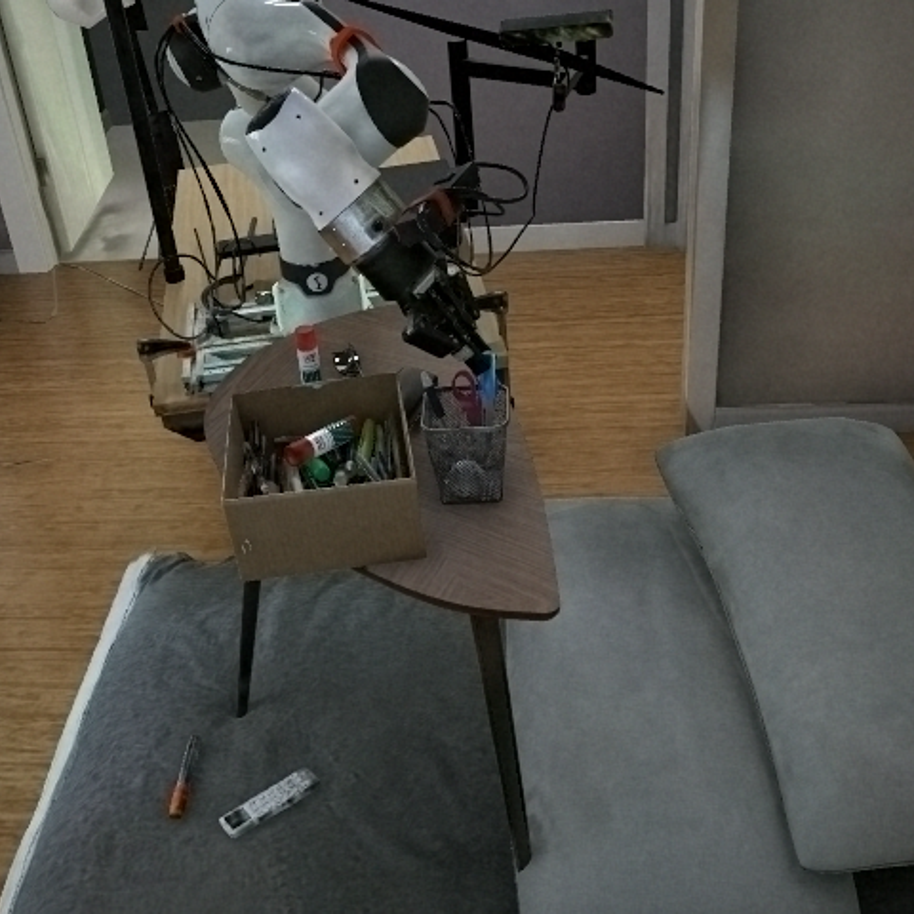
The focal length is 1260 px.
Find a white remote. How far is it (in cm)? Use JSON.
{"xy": [282, 789], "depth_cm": 173.3}
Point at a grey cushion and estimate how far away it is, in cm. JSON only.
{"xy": [796, 518], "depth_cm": 168.4}
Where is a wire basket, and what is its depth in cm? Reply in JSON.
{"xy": [446, 494], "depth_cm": 146.0}
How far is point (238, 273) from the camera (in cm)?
248.2
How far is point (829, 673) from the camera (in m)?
1.494
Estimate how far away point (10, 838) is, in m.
2.342
